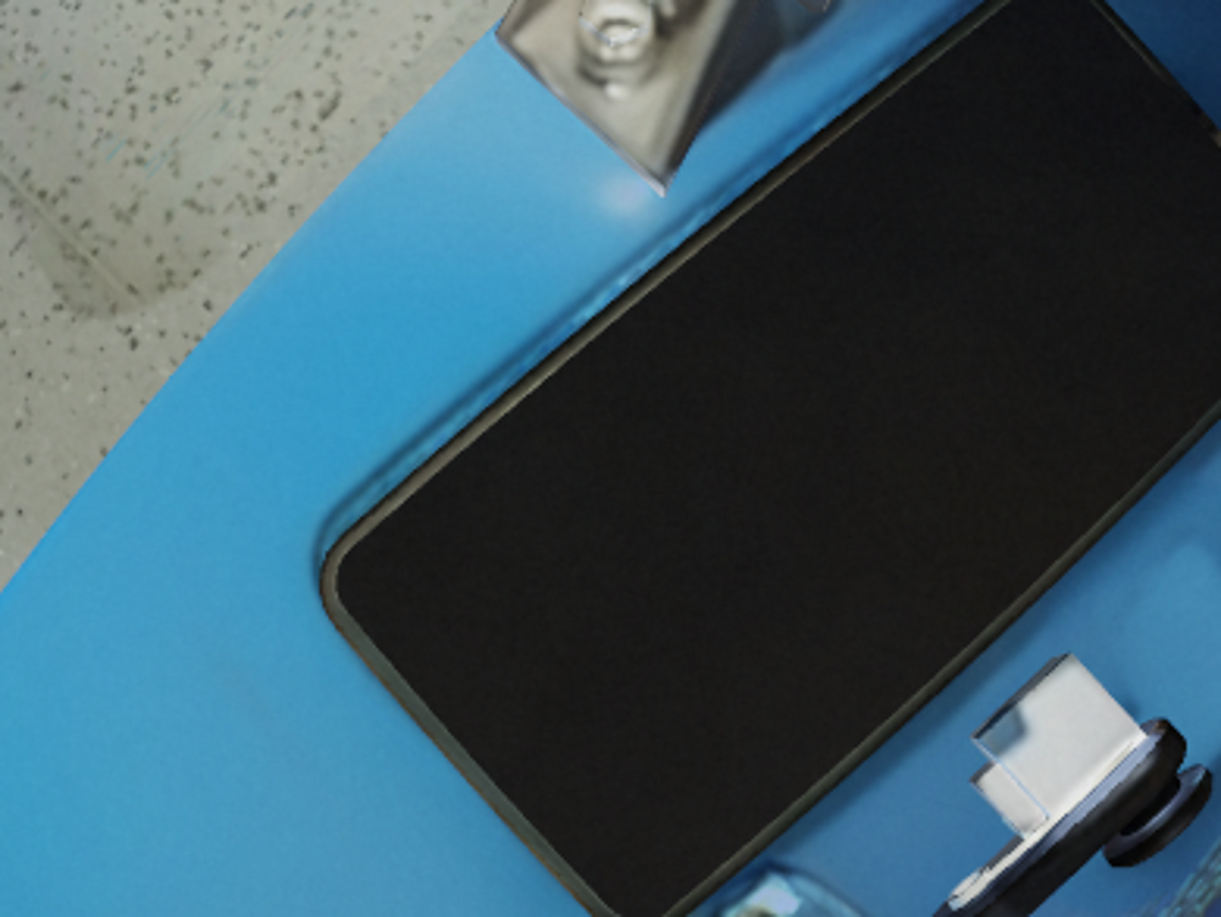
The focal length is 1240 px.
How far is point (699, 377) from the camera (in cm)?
19.0
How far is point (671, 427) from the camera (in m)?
0.19
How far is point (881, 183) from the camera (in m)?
0.20
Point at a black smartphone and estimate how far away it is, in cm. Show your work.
Pixel: (527, 608)
Opposite edges: (667, 254), (1000, 635)
Apparent span = √((1000 − 667)² + (635 − 254)²) = 506 px
Physical span ≈ 7.9 cm
Distance = focal length × physical span ÷ apparent span = 1240 × 7.9 ÷ 506 = 19.4 cm
